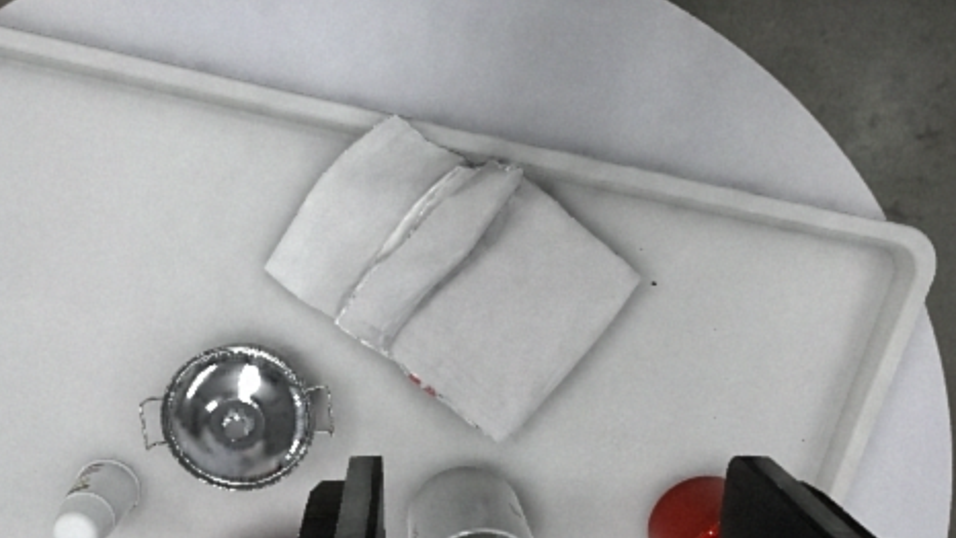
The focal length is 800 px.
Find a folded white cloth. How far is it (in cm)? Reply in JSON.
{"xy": [450, 288], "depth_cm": 51.3}
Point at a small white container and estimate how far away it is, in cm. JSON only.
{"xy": [87, 522], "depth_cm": 49.4}
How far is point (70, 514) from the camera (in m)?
0.49
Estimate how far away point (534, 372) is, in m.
0.52
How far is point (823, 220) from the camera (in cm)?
50.8
